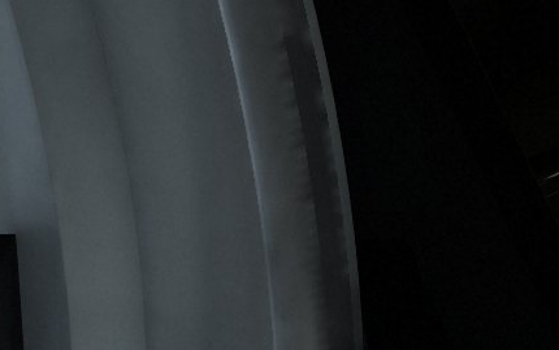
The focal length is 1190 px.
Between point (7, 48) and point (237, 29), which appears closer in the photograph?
point (237, 29)

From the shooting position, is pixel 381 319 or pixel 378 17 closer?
pixel 381 319

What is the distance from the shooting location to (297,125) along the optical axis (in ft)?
0.31

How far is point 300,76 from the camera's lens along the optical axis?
9.6 centimetres

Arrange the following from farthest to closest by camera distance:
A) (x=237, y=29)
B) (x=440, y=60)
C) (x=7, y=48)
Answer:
(x=440, y=60) > (x=7, y=48) > (x=237, y=29)

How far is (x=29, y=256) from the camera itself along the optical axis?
0.12 metres

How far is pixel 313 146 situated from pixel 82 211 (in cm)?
3.0

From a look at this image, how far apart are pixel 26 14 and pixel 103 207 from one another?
2.0cm

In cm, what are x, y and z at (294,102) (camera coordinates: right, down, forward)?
(0.1, -0.6, 9.6)

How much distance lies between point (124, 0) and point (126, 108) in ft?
0.03

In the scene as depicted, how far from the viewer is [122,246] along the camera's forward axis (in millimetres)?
117

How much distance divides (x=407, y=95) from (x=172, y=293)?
0.180ft

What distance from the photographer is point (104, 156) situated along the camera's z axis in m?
0.12

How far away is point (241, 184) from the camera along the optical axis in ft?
0.35

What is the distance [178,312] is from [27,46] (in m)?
0.03

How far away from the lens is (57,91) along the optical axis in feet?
0.37

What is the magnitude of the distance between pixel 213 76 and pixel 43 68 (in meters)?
0.02

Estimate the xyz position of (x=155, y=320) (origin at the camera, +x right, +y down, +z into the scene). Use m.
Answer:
(-0.012, 0.014, 0.118)

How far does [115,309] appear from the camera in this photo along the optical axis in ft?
0.39

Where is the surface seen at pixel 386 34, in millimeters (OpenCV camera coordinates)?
(14, -19, 157)

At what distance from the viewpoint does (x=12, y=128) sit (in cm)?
11.9

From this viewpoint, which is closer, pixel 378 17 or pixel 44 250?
pixel 44 250

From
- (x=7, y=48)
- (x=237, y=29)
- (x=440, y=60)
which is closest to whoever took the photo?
(x=237, y=29)
